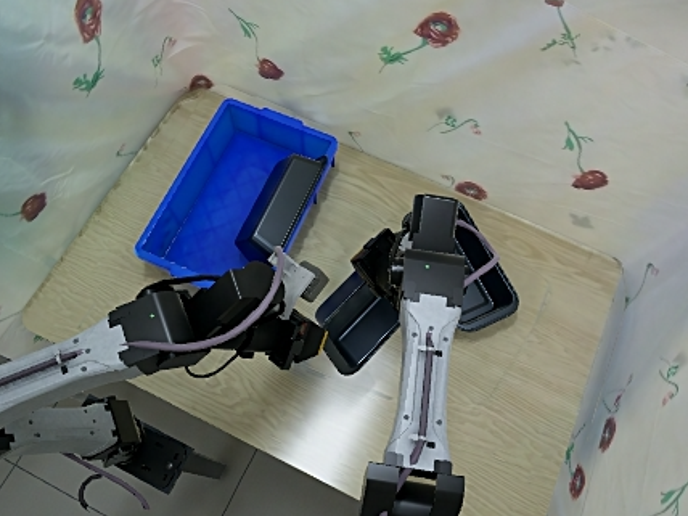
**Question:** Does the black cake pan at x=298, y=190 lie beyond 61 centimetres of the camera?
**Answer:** Yes

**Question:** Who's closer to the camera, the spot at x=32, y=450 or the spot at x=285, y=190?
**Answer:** The spot at x=32, y=450

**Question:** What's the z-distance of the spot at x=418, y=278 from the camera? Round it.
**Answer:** 63 centimetres

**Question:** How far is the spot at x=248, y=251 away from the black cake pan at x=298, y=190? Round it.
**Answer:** 14 centimetres

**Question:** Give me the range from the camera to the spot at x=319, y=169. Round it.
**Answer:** 109 centimetres

